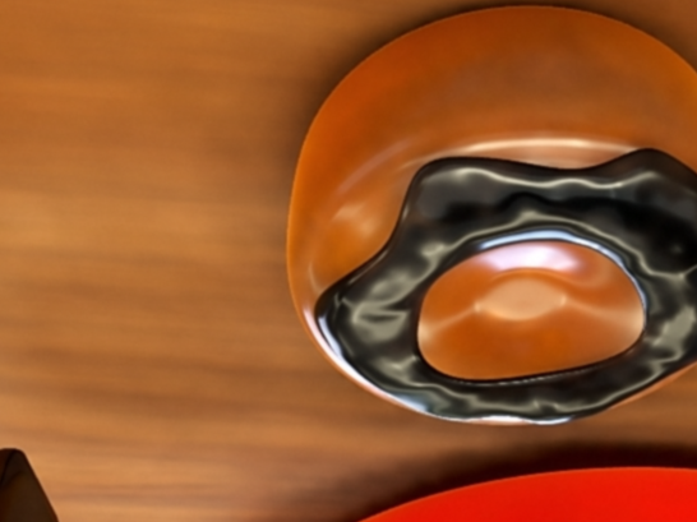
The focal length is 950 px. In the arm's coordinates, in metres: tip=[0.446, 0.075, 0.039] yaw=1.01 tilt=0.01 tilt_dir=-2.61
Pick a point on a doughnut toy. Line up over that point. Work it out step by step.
Doughnut toy: pixel (601, 190)
Spot straight below the gripper: (412, 357)
Gap right in the picture ≈ 0.020 m
Gap up in the picture ≈ 0.029 m
Picture right, in the arm's axes = (cos(yaw), sin(yaw)) = (cos(1.01), sin(1.01)) = (0.532, 0.847)
Picture up, in the arm's axes = (-sin(yaw), cos(yaw)) = (-0.847, 0.532)
Move = gap right × picture right + gap up × picture up = 0.020 × (0.532, 0.847) + 0.029 × (-0.847, 0.532) = (-0.014, 0.032) m
Target = tip + move = (0.446, 0.075) + (-0.014, 0.032) = (0.432, 0.107) m
Length of the move = √((-0.014)² + 0.032²) = 0.035 m
Lined up already (within 0.02 m)? 0.035 ≥ 0.02, so no
